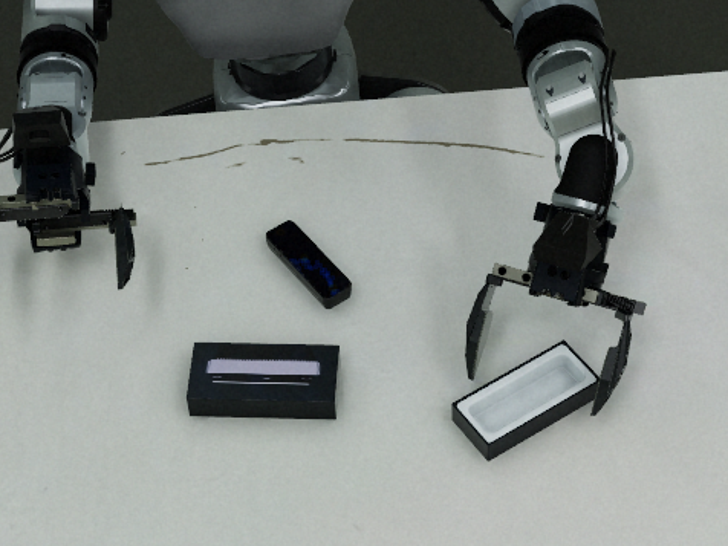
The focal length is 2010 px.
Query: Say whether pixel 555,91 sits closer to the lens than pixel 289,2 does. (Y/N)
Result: Y
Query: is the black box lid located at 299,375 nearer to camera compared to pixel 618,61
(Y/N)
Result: Y
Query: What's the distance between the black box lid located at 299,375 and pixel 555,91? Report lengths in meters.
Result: 0.28 m
